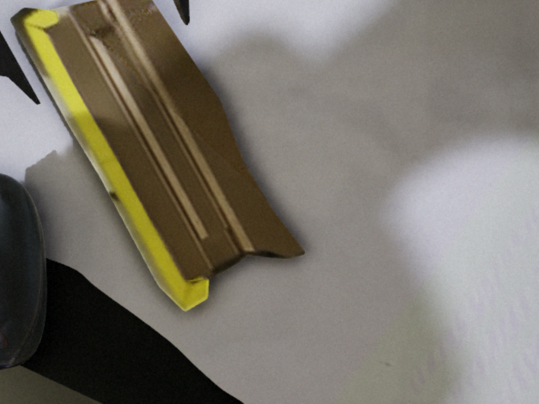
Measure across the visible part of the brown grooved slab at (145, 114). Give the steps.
Actual size ≈ 16.5 cm
Endpoints: (82, 2), (230, 267)
Size in the image = √((230 - 82)² + (267 - 2)²) = 304 px
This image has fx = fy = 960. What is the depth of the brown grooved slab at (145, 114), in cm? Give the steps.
Depth = focal length × actual size / size in the image = 960 × 16.5 / 304 = 52.1 cm
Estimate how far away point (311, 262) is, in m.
0.52
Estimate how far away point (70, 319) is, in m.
0.51
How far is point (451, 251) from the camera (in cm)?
51.7
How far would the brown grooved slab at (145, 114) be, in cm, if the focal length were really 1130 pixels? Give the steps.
Depth = focal length × actual size / size in the image = 1130 × 16.5 / 304 = 61.3 cm
